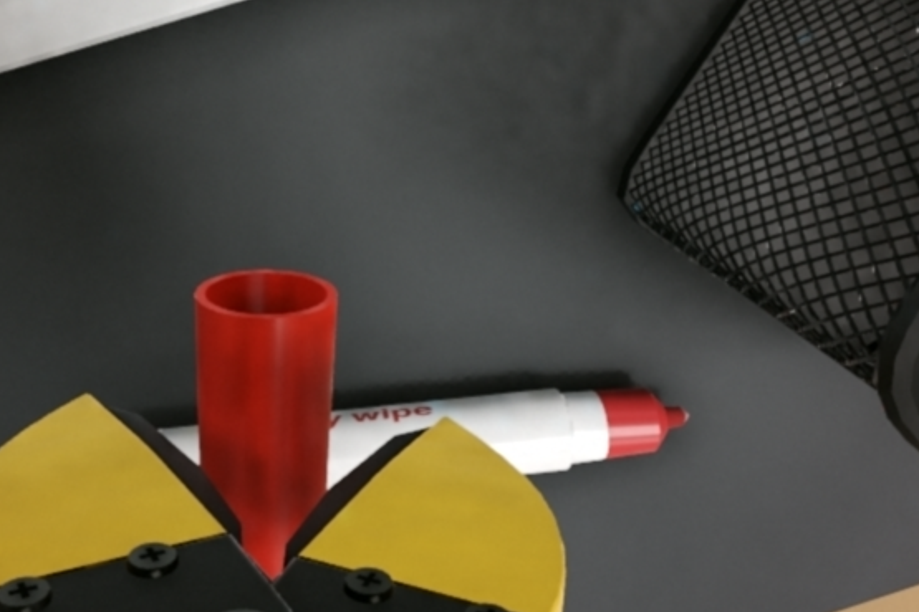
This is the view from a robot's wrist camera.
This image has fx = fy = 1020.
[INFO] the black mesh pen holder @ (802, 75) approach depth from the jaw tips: 83 mm.
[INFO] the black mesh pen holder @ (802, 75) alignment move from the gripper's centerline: Right: 110 mm, then up: 32 mm.
